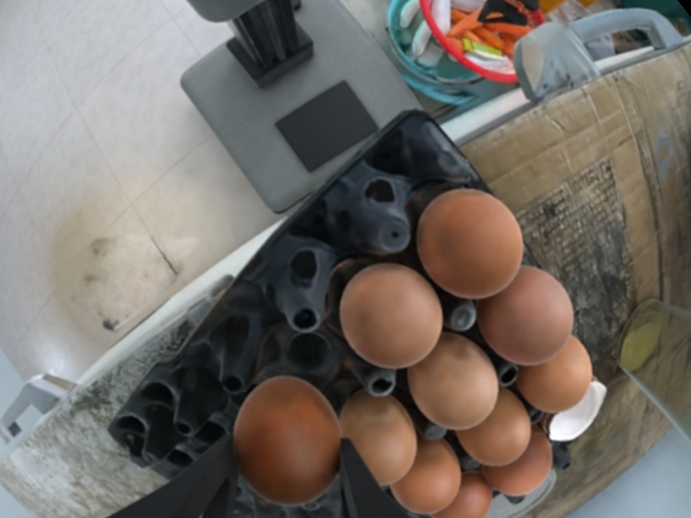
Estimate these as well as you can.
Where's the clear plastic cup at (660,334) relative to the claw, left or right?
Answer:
Pretty sure it's right.
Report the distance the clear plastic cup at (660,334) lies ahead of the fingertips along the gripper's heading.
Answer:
Roughly 5.1 cm.
